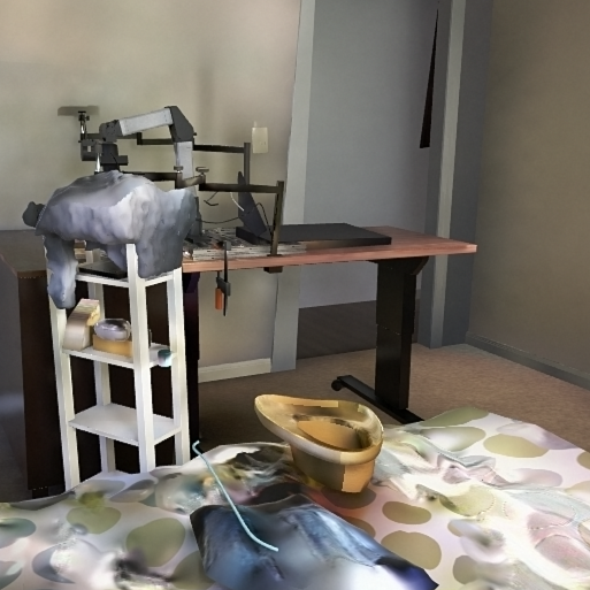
> What depth would a depth sensor at the camera report for the dark grey garment at [121, 208]? (in feet)
~5.7 ft
> What depth would a depth sensor at the camera report for the hat at [314, 426]? (in feet)
~6.0 ft
> What depth would a depth sensor at the camera report for the spot at [589, 562]? (in feet)
~4.9 ft
> What depth would a depth sensor at the camera report for the small carton at [83, 332]? (in feet)
~6.7 ft
> What depth would a depth sensor at the camera report for the spot at [196, 314]? (in feet)
~8.6 ft
